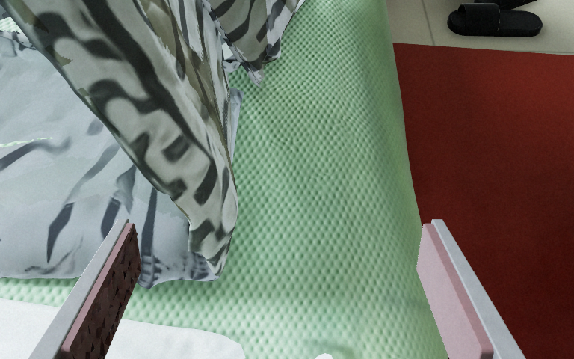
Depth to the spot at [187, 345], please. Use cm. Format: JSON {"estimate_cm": 31.0}
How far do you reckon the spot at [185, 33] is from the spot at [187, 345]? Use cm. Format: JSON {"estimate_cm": 20.0}
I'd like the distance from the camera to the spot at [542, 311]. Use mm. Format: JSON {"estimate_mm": 542}
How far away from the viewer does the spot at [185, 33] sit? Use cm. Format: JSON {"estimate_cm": 31.8}
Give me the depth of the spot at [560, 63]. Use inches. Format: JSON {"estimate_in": 32.4}
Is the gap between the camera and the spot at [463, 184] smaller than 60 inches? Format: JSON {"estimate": true}
